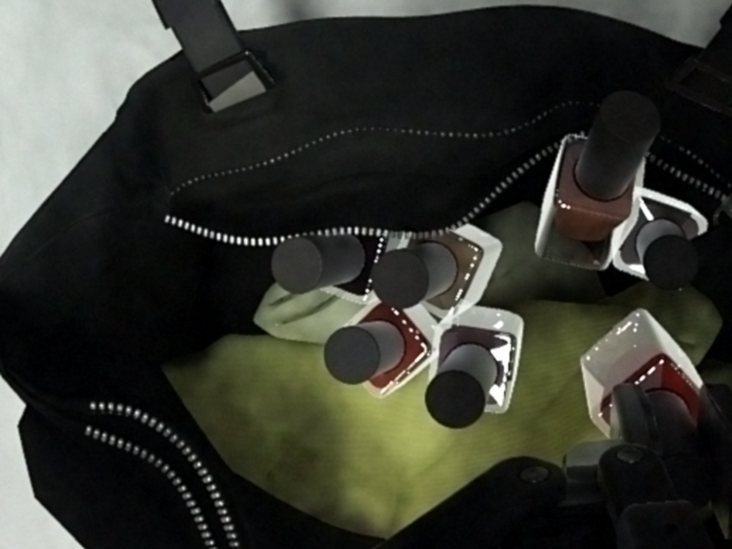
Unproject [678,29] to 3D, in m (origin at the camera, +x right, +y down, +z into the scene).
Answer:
(0.123, -0.104, 0.256)

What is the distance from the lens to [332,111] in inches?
8.09

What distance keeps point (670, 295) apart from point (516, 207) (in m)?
0.065

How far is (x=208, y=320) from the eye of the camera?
0.317 m

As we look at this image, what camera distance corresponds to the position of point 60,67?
31.6 cm

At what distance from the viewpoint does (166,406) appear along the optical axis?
217mm

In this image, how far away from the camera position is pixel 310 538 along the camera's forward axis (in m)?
0.217

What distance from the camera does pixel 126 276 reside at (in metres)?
0.233

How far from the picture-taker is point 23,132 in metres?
0.329

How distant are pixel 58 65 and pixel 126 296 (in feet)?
0.496

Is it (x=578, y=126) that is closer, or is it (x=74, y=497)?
(x=74, y=497)

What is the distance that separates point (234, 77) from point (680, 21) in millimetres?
183

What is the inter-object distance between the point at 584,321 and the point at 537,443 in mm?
54

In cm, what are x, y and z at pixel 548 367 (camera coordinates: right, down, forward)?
(6.8, 3.4, 25.2)

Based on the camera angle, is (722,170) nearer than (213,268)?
Yes

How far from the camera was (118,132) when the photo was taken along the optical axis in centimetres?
18.5
